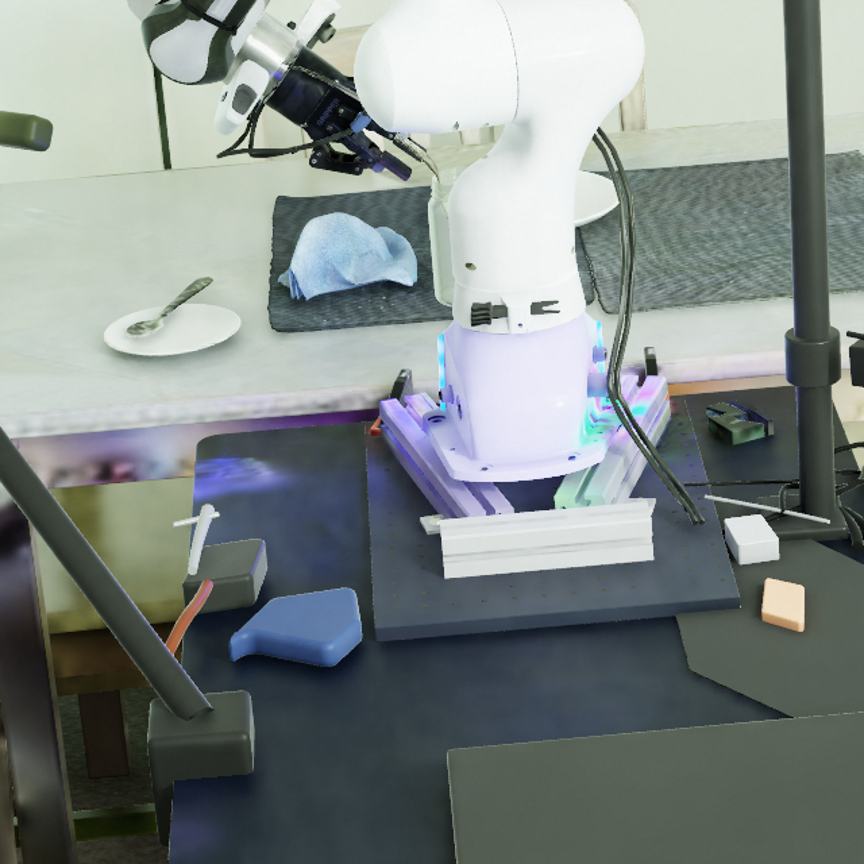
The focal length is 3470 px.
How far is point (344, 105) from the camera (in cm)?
368.1
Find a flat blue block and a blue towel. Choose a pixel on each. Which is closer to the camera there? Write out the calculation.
Flat blue block: at (285, 621), depth ~ 287.9 cm
Blue towel: at (362, 249), depth ~ 362.9 cm
Depths: 287.9 < 362.9
Closer: flat blue block
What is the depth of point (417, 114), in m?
2.97
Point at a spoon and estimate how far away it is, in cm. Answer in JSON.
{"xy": [135, 330], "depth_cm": 353.2}
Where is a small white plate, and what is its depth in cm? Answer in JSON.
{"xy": [188, 331], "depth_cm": 352.9}
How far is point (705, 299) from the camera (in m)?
3.51
